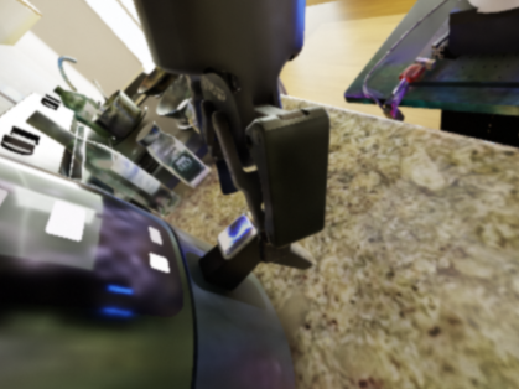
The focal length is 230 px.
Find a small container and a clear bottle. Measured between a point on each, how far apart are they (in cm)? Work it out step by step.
Small container: at (191, 176), depth ≈ 55.5 cm
Clear bottle: at (135, 187), depth ≈ 49.4 cm
Offset in the image plane ≈ 10.7 cm
Depth offset = 55.5 - 49.4 = 6.1 cm
Distance = √(offset in the image plane² + depth offset²) = √(10.7² + 6.1²) = 12.3 cm
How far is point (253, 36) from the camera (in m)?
0.085
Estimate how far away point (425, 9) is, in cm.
67.7
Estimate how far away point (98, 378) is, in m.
0.102
